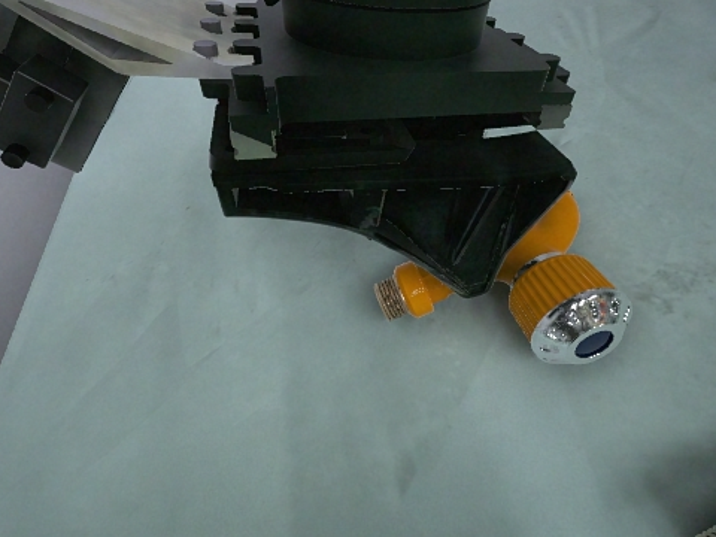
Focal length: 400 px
What distance is the surface at (x=664, y=472) from the camera at? I need it in meters. A rough figure will do.
It's roughly 0.13 metres from the lens.

I want the one farther from the camera, the surface at (x=123, y=52) or the surface at (x=117, y=230).
It's the surface at (x=117, y=230).

Range to the surface at (x=72, y=443)? I need it in meters. A rough figure will do.
Approximately 0.23 metres.

is the surface at (x=516, y=221) nearer to camera compared to the surface at (x=284, y=155)
Nope

Please tell me the depth of the surface at (x=563, y=478) as seen from the camera. I need it in meters. A rough figure will do.
Approximately 0.14 metres.

